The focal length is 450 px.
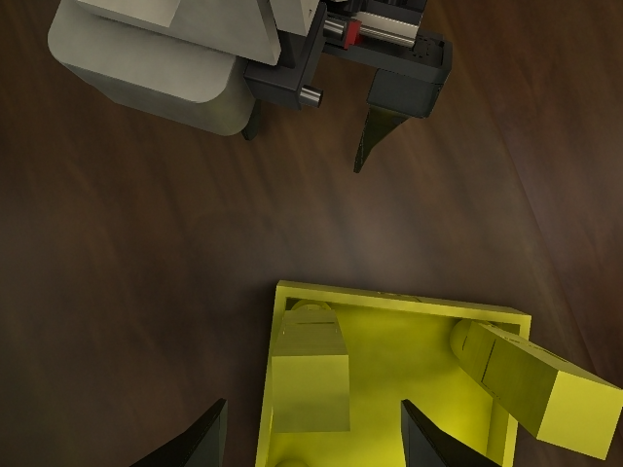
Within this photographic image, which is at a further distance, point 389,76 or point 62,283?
point 62,283

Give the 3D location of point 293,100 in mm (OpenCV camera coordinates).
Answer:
(-4, -30, 101)

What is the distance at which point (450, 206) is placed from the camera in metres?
0.31

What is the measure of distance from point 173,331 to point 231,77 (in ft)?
0.84

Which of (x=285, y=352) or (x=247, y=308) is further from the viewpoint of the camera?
(x=247, y=308)

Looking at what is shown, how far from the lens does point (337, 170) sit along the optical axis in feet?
1.02

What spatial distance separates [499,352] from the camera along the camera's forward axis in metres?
0.24

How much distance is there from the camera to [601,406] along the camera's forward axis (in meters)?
0.18

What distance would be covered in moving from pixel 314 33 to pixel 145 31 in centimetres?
3.6

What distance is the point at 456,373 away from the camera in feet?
1.01

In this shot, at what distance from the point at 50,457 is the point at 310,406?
0.817 feet

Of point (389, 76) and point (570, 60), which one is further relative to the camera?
point (570, 60)

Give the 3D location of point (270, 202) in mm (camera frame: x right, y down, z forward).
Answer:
(-29, -21, 311)

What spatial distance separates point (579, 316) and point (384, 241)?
0.15 meters

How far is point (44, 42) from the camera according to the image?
0.31 m

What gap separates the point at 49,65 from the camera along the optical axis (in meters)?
0.31

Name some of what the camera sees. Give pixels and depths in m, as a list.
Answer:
- yellow table leg [505, 360]: 0.229 m

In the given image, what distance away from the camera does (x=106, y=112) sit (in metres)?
0.31
